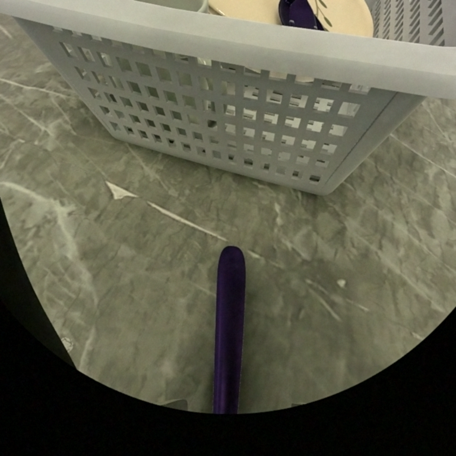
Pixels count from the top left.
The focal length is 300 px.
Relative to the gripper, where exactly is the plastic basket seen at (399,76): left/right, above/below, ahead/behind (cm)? 6 cm to the right, 11 cm up and 2 cm forward.
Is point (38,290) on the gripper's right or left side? Point (38,290)? left.
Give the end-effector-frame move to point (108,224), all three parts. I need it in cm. To get to point (108,224): 8 cm to the left, 4 cm up and 10 cm forward.
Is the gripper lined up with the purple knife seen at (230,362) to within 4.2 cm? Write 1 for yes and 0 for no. 1
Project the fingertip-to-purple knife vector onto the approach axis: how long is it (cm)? 4 cm along the approach axis.
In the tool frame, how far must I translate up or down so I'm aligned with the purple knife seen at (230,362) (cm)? The gripper's vertical error to the purple knife seen at (230,362), expressed in its own frame, is 2 cm down.
